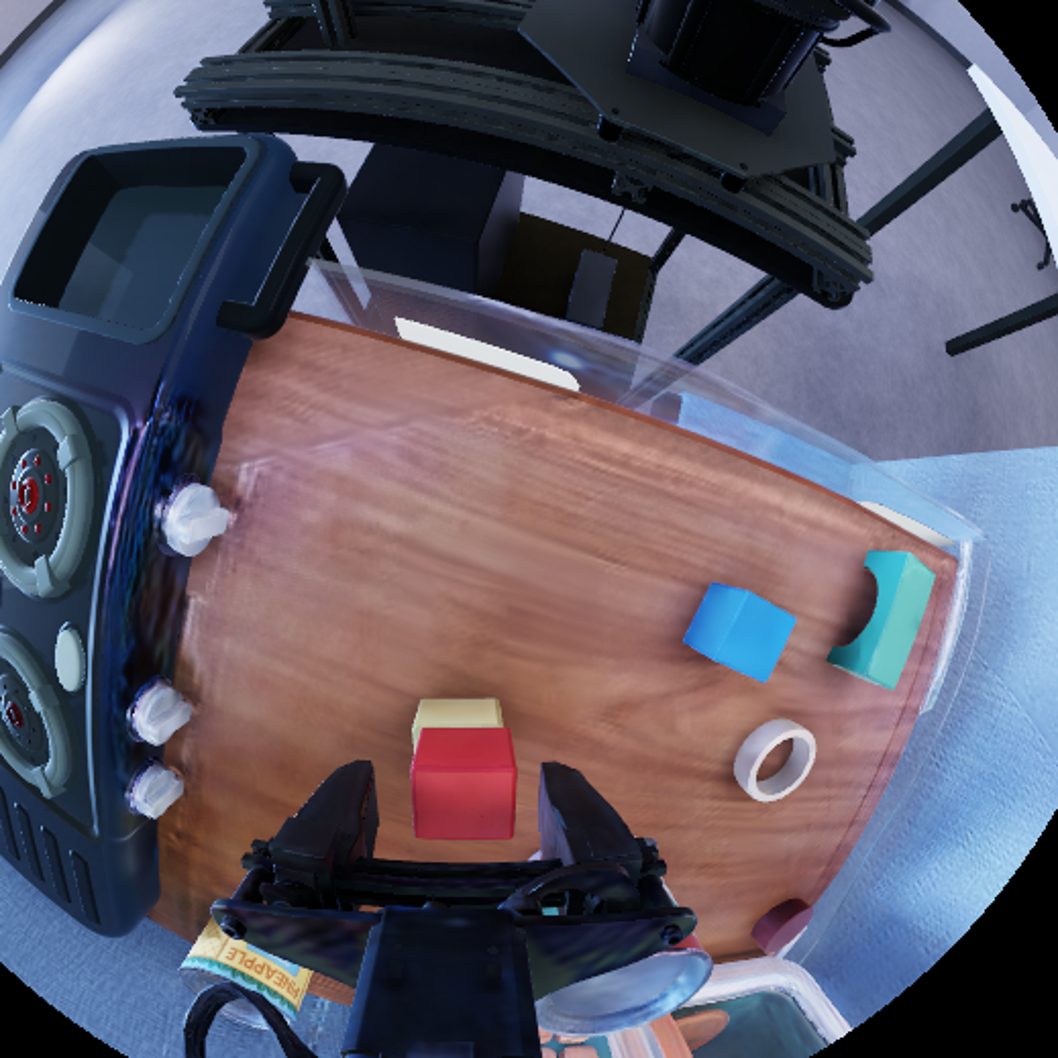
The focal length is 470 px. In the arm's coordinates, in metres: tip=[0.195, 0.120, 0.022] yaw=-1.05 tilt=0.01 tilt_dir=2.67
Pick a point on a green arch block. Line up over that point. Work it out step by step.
Green arch block: at (885, 643)
Where the gripper would land: (460, 765)
Gap right in the picture ~ 0.190 m
Gap up in the picture ~ 0.024 m
Picture right, in the arm's axes = (cos(yaw), sin(yaw)) = (cos(-1.05), sin(-1.05)) = (0.498, -0.867)
Picture up, in the arm's axes = (-sin(yaw), cos(yaw)) = (0.867, 0.498)
Move = gap right * picture right + gap up * picture up = 0.190 * (0.498, -0.867) + 0.024 * (0.867, 0.498) = (0.115, -0.153) m
Target = tip + move = (0.195, 0.120) + (0.115, -0.153) = (0.310, -0.033) m
Distance to move = sqrt(0.115**2 + (-0.153)**2) = 0.191 m
Lined up already (within 0.02 m)? 0.191 >= 0.02, so no
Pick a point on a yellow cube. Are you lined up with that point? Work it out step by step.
Yellow cube: at (439, 716)
Where the gripper would land: (460, 765)
Gap right in the picture ~ -0.008 m
Gap up in the picture ~ 0.016 m
Picture right, in the arm's axes = (cos(yaw), sin(yaw)) = (cos(-1.05), sin(-1.05)) = (0.498, -0.867)
Picture up, in the arm's axes = (-sin(yaw), cos(yaw)) = (0.867, 0.498)
Move = gap right * picture right + gap up * picture up = -0.008 * (0.498, -0.867) + 0.016 * (0.867, 0.498) = (0.010, 0.015) m
Target = tip + move = (0.195, 0.120) + (0.010, 0.015) = (0.205, 0.135) m
Distance to move = sqrt(0.010**2 + 0.015**2) = 0.018 m
Lined up (within 0.02 m)? 0.018 < 0.02, so yes
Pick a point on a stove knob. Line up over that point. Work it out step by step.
Stove knob: at (194, 512)
Where the gripper would land: (460, 765)
Gap right in the picture ~ -0.102 m
Gap up in the picture ~ 0.089 m
Picture right, in the arm's axes = (cos(yaw), sin(yaw)) = (cos(-1.05), sin(-1.05)) = (0.498, -0.867)
Picture up, in the arm's axes = (-sin(yaw), cos(yaw)) = (0.867, 0.498)
Move = gap right * picture right + gap up * picture up = -0.102 * (0.498, -0.867) + 0.089 * (0.867, 0.498) = (0.026, 0.133) m
Target = tip + move = (0.195, 0.120) + (0.026, 0.133) = (0.221, 0.253) m
Distance to move = sqrt(0.026**2 + 0.133**2) = 0.136 m
Lined up already (within 0.02 m)? 0.136 >= 0.02, so no
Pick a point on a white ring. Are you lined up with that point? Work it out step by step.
White ring: at (802, 738)
Where the gripper would land: (460, 765)
Gap right in the picture ~ 0.161 m
Gap up in the picture ~ -0.023 m (as if seen from straight overhead; perspective puts the point's pixel above the landing spot)
Picture right, in the arm's axes = (cos(yaw), sin(yaw)) = (cos(-1.05), sin(-1.05)) = (0.498, -0.867)
Picture up, in the arm's axes = (-sin(yaw), cos(yaw)) = (0.867, 0.498)
Move = gap right * picture right + gap up * picture up = 0.161 * (0.498, -0.867) + (-0.023) * (0.867, 0.498) = (0.060, -0.151) m
Target = tip + move = (0.195, 0.120) + (0.060, -0.151) = (0.255, -0.031) m
Distance to move = sqrt(0.060**2 + (-0.151)**2) = 0.162 m
Lined up (within 0.02 m)? 0.162 >= 0.02, so no
